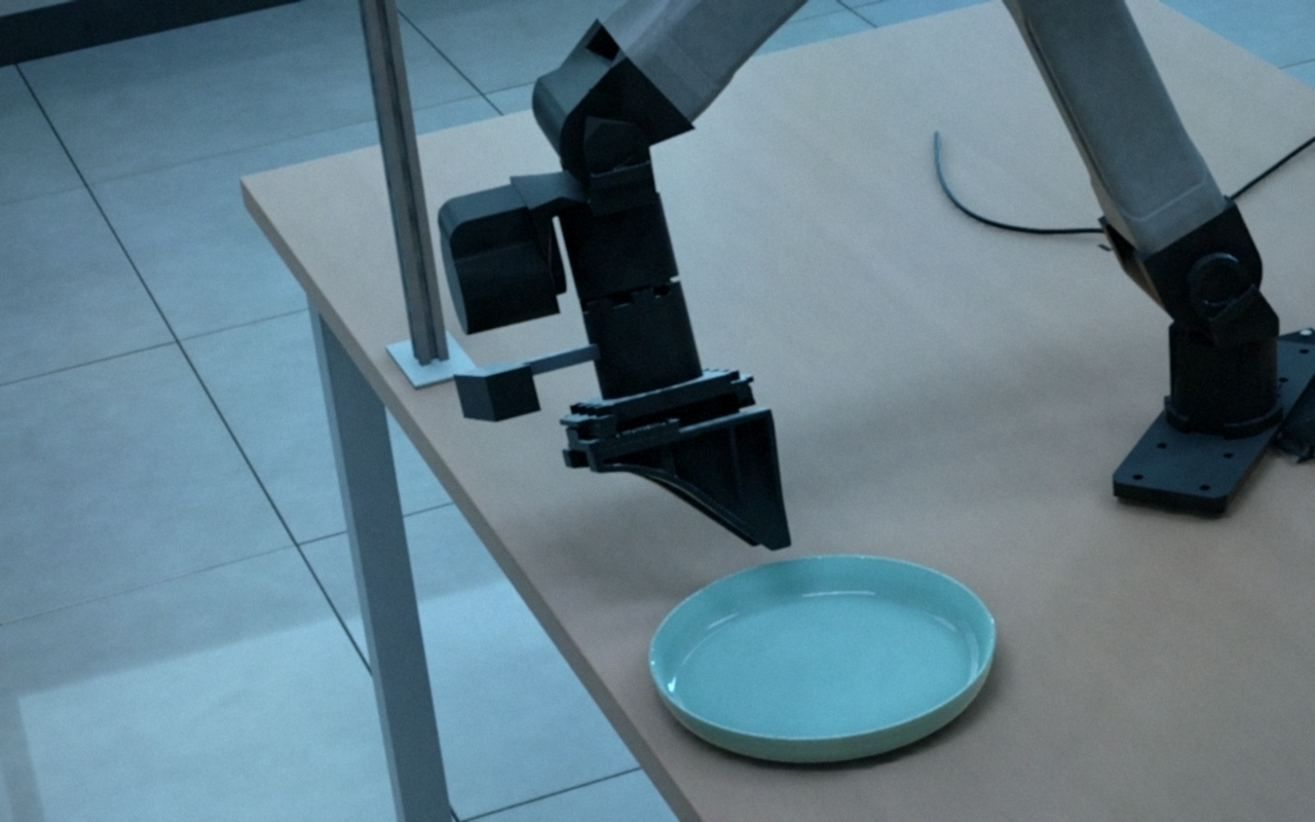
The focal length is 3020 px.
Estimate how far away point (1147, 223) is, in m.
1.684
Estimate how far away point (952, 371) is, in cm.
190.6
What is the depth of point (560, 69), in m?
1.619
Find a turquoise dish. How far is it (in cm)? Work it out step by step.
Position in the image: (782, 688)
Endpoints: (649, 658), (992, 658)
Span in pixels = 992 - 649 = 343 px
Real span ~ 18.1 cm
Distance = focal length * real span / span in pixels = 3020 * 18.1 / 343 = 159.4 cm
